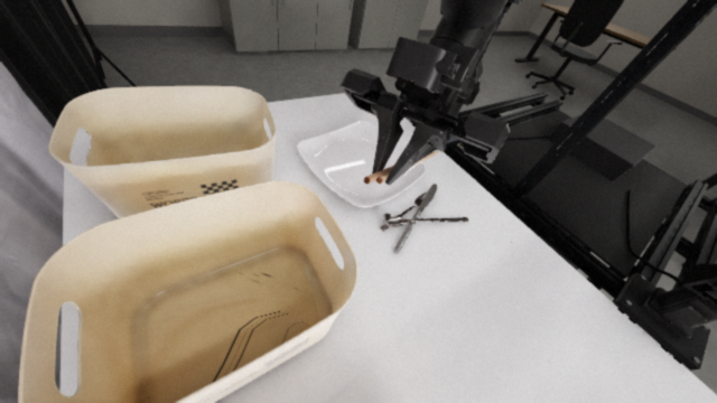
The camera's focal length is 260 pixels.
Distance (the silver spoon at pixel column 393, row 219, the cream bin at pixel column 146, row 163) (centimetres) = 38
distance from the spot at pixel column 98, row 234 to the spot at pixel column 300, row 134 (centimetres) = 44
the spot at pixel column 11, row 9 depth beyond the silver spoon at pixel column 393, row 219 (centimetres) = 32
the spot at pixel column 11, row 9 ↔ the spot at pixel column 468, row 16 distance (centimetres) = 140
